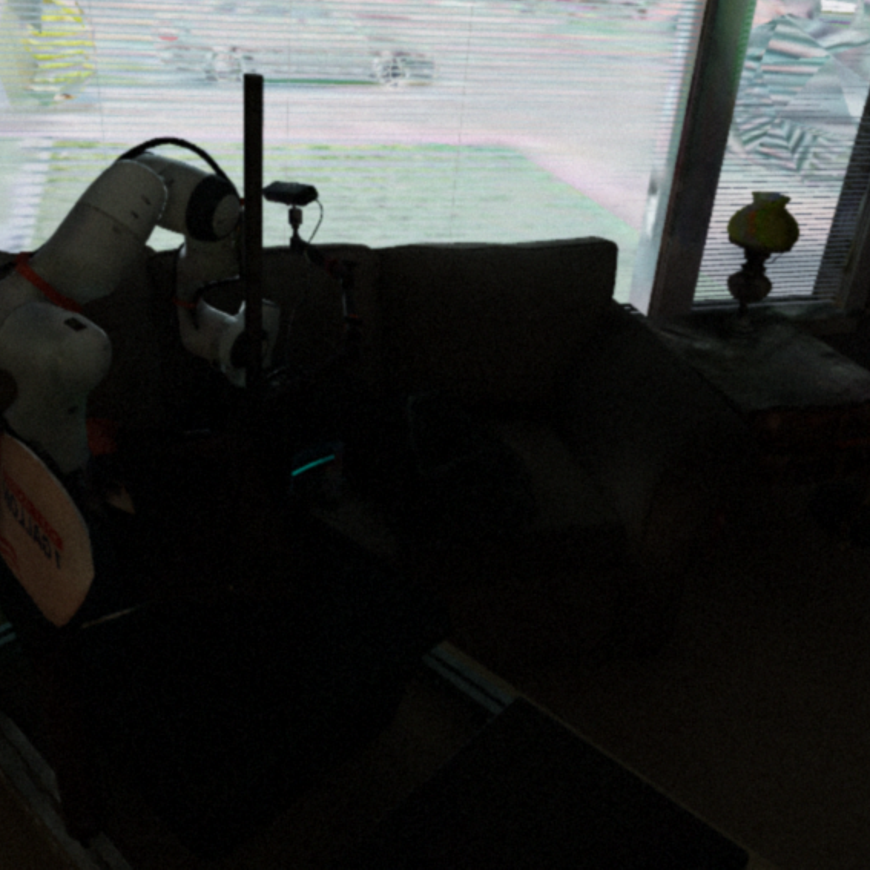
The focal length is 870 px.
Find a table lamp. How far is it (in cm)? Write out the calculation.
Position in the image: (764, 220)
Endpoints: (750, 343), (768, 191)
Size in the image = √((768 - 750)² + (343 - 191)²) = 153 px
True size ≈ 45.8 cm
Distance from the camera = focal length × true size / size in the image = 870 × 45.8 / 153 = 260.4 cm
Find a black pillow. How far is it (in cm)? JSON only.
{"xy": [411, 470], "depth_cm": 195.2}
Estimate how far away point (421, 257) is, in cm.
238.2
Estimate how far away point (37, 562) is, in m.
0.787
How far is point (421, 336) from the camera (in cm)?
235.2
